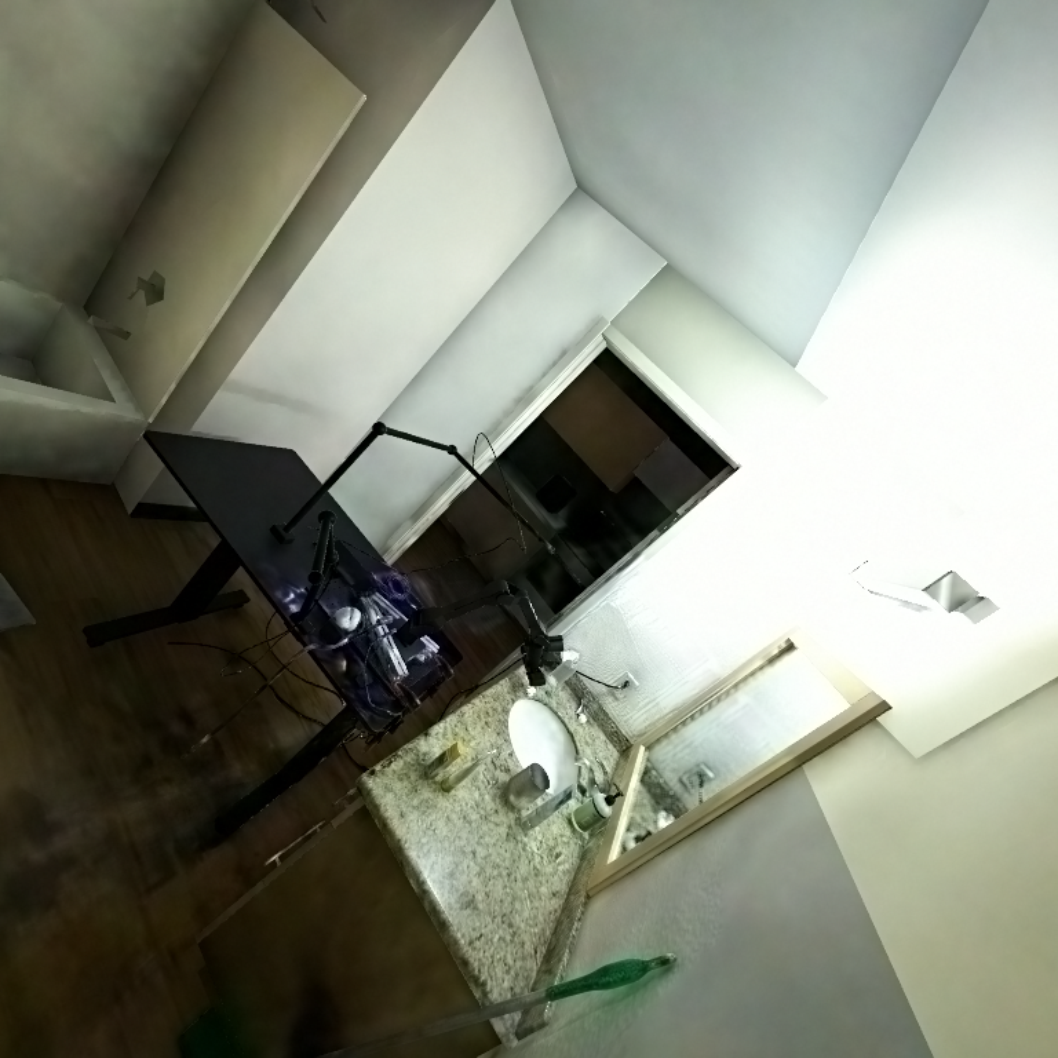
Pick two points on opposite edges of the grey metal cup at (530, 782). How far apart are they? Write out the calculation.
True size ≈ 13.0 cm
Edges: (508, 800), (546, 771)
Size in pixels = √((546 - 508)² + (800 - 771)²) = 48 px
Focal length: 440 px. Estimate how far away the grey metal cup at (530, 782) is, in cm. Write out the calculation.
Depth = focal length · true size / size in pixels = 440 · 13.0 / 48 = 119.2 cm
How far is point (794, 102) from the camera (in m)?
0.884
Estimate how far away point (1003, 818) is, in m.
0.547
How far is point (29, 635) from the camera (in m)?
1.419
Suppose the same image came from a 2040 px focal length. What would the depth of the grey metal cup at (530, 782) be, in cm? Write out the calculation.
Depth = focal length · true size / size in pixels = 2040 · 13.0 / 48 = 552.5 cm
